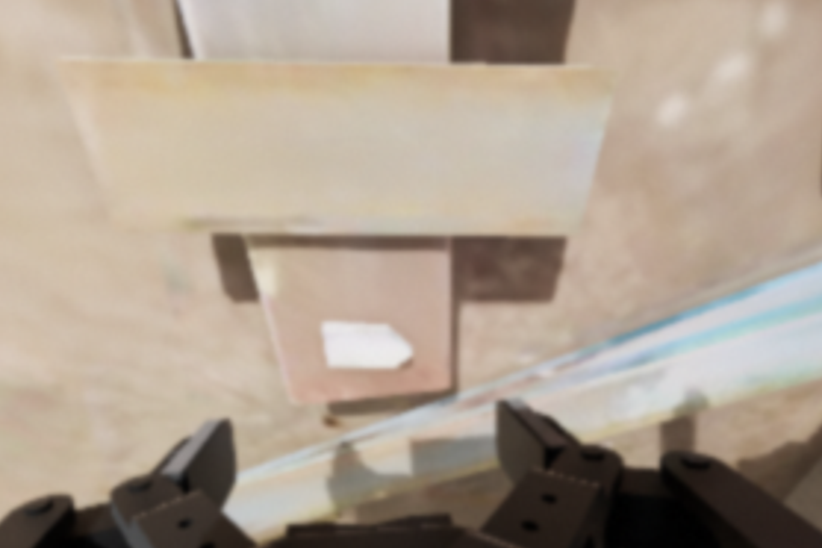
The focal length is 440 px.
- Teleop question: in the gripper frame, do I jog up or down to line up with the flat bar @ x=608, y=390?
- Down
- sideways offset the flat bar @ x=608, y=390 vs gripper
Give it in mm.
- Right: 134 mm
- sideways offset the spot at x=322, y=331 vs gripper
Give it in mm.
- Left: 16 mm
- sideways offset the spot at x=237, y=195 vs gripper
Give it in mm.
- Left: 42 mm
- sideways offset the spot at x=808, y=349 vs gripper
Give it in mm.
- Right: 230 mm
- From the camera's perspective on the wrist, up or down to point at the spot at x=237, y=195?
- Up
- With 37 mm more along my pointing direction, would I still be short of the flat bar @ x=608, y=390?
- Yes
